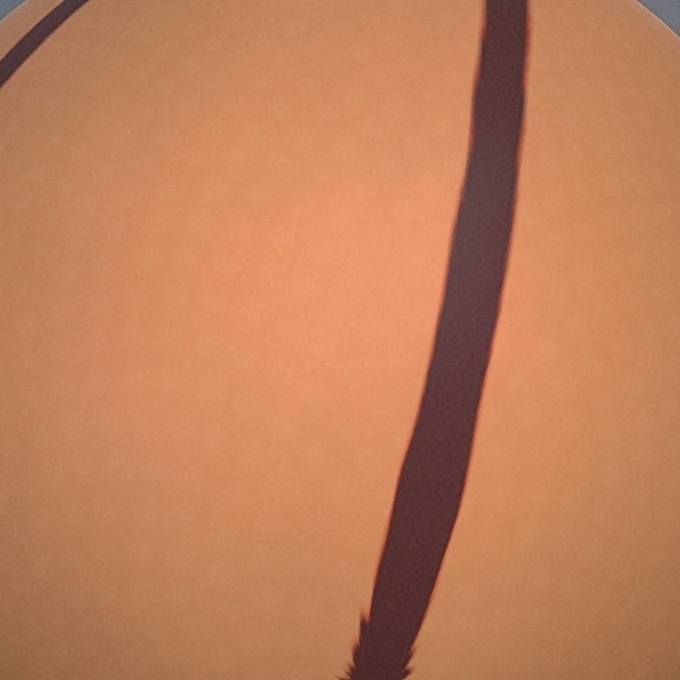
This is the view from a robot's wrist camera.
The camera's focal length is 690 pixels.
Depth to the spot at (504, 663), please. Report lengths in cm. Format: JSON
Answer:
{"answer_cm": 4}
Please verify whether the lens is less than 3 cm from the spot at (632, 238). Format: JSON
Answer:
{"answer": false}
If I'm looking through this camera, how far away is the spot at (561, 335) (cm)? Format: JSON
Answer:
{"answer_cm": 4}
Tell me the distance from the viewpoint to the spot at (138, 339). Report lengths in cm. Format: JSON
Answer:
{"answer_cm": 4}
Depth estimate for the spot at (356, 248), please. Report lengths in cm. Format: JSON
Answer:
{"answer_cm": 4}
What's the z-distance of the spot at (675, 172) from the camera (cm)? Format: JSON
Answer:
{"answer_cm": 5}
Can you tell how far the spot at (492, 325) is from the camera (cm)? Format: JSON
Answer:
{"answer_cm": 4}
